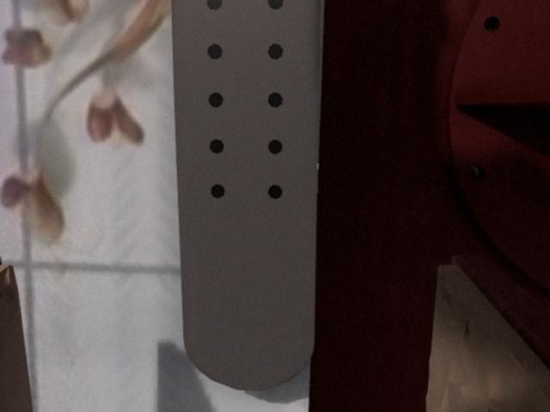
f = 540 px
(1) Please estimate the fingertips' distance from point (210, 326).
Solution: Right now, point (210, 326) is 0.9 inches from the gripper tips.
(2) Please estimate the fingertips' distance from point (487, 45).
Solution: Right now, point (487, 45) is 11.9 inches from the gripper tips.
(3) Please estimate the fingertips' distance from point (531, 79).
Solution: Right now, point (531, 79) is 12.1 inches from the gripper tips.
